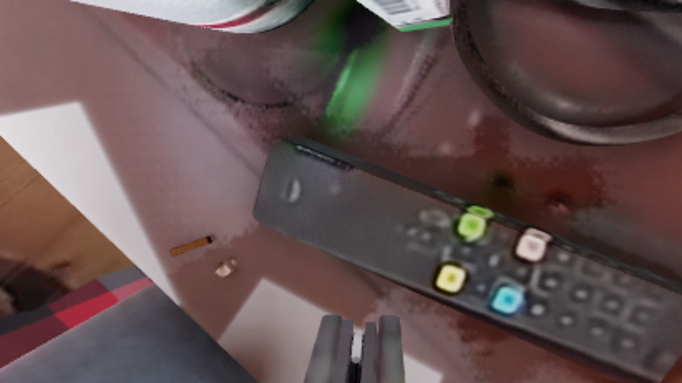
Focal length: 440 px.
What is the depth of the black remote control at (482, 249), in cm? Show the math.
Physical size: about 4.2 cm
Endpoints: (456, 310), (498, 212)
Size in the image = sqrt((498 - 456)^2 + (310 - 212)^2) = 107 px
Depth = focal length * physical size / size in the image = 440 * 4.2 / 107 = 17.3 cm
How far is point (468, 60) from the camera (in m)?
0.156
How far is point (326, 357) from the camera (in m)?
0.075
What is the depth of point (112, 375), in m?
0.222
